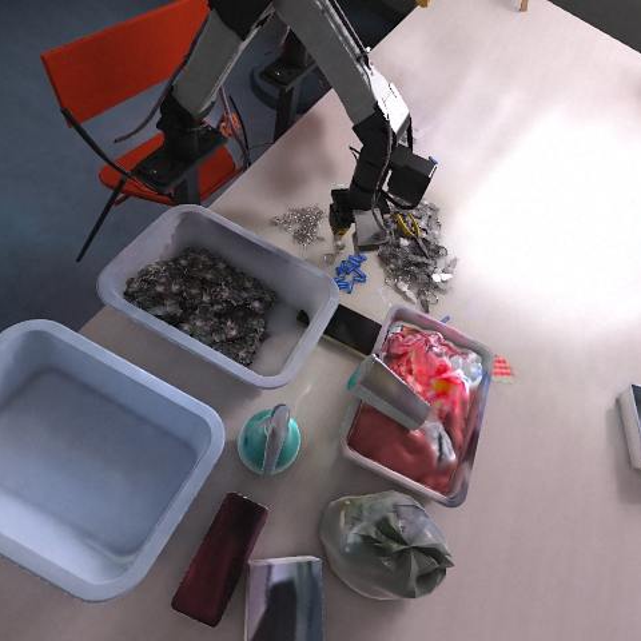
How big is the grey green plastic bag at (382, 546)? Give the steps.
Actual span ~ 16.5 cm
Edge pixels: (330, 564), (439, 528)
Span in pixels = sqrt((439 - 330)**2 + (564 - 528)**2) = 115 px
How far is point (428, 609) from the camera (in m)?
0.580
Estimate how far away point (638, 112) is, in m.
1.493
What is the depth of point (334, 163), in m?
0.956
